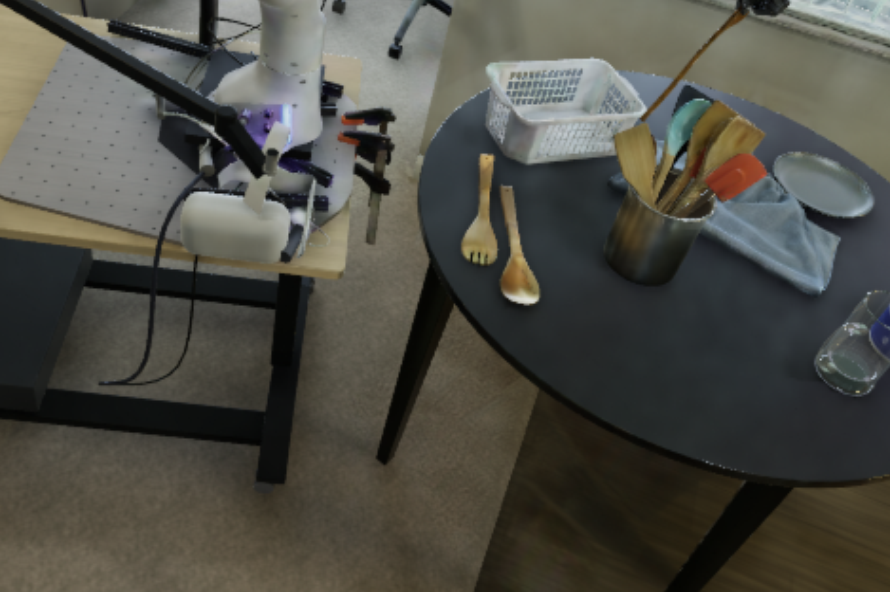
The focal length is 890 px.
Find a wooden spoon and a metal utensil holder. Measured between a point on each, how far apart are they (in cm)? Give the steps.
Wooden spoon: pixel (517, 272), depth ≈ 147.6 cm
Metal utensil holder: pixel (648, 255), depth ≈ 146.7 cm
Difference across the image ≈ 21.7 cm
Depth difference = 147.6 − 146.7 = 0.9 cm
Distance = √(difference across the image² + depth difference²) = √(21.7² + 0.9²) = 21.7 cm
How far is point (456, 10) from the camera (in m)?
2.444
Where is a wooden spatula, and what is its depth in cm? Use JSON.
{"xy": [638, 164], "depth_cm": 140.0}
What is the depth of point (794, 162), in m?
1.841
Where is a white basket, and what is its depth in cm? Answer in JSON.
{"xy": [539, 137], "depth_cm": 165.9}
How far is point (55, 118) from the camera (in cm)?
163.3
